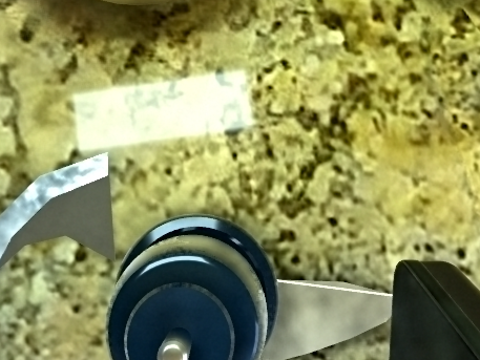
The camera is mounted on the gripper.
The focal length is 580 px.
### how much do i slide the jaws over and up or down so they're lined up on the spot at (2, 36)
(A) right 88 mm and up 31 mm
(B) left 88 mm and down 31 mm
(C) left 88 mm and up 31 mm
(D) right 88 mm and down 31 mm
(C) left 88 mm and up 31 mm

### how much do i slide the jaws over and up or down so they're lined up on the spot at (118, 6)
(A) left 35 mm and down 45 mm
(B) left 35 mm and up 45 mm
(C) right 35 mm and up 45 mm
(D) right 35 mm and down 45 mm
(B) left 35 mm and up 45 mm

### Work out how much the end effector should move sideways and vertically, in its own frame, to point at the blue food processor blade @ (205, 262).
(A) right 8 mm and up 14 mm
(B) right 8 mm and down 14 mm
(B) right 8 mm and down 14 mm

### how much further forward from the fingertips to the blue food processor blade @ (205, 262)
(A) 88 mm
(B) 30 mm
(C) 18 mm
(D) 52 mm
(D) 52 mm

